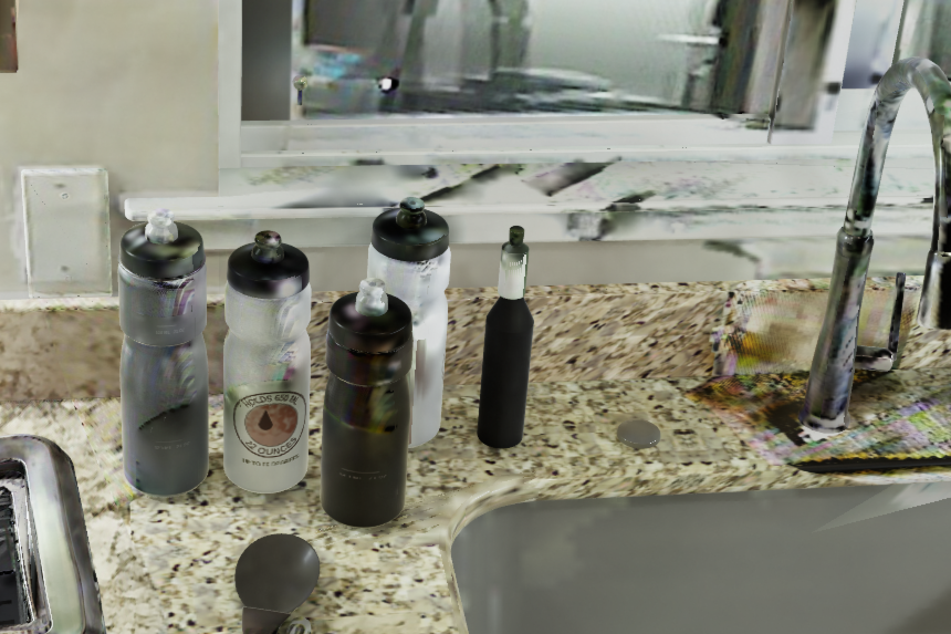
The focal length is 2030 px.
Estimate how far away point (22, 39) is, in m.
1.67
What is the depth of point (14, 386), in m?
1.82
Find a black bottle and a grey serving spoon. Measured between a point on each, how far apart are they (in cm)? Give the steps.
Black bottle: at (504, 427), depth ≈ 181.7 cm
Grey serving spoon: at (275, 564), depth ≈ 165.4 cm
Offset across the image ≈ 21.2 cm
Depth offset = 181.7 − 165.4 = 16.3 cm
Total distance = √(offset across the image² + depth offset²) = √(21.2² + 16.3²) = 26.7 cm
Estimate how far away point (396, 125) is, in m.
1.85
